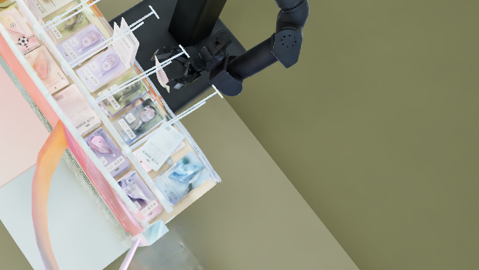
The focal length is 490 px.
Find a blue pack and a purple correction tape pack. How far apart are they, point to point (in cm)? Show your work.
Blue pack: pixel (175, 178), depth: about 156.7 cm
Purple correction tape pack: pixel (98, 65), depth: about 163.6 cm
Offset in the image plane: about 44.2 cm
Depth offset = 163.6 - 156.7 = 6.9 cm
Total distance = sqrt(offset in the image plane^2 + depth offset^2) = sqrt(44.2^2 + 6.9^2) = 44.7 cm
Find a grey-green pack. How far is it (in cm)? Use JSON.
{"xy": [138, 123], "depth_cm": 158.4}
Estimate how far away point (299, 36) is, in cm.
137.6
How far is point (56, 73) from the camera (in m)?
1.614
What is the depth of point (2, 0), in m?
1.683
